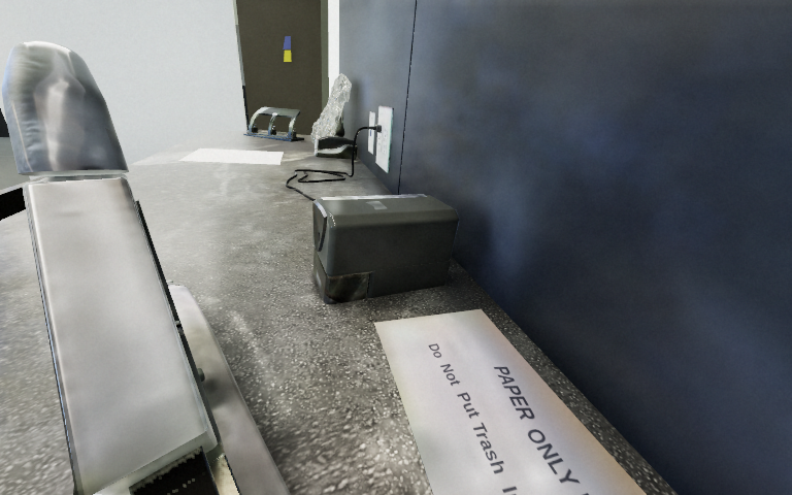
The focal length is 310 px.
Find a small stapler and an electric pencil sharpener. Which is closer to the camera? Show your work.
Small stapler: pixel (339, 149), depth ~ 108.8 cm
Electric pencil sharpener: pixel (402, 249), depth ~ 33.0 cm
Depths: 33.0 < 108.8
Answer: electric pencil sharpener
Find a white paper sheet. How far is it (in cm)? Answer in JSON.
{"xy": [234, 157], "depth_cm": 95.9}
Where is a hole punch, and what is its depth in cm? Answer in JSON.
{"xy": [292, 136], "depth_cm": 136.9}
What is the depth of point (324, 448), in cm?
19.4
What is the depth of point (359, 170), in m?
0.95
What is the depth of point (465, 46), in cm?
39.7
